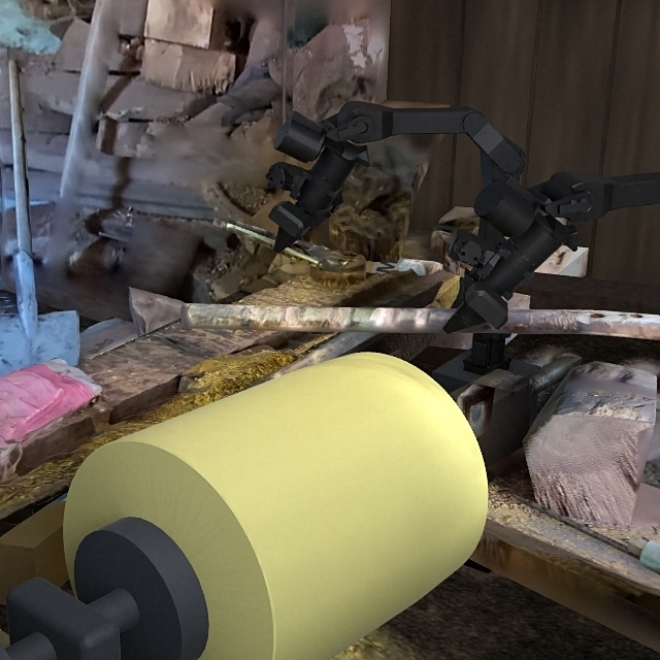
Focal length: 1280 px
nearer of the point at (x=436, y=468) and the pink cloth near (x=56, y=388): point at (x=436, y=468)
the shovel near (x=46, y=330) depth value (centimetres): 300
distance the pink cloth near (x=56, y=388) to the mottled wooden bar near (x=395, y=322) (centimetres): 59
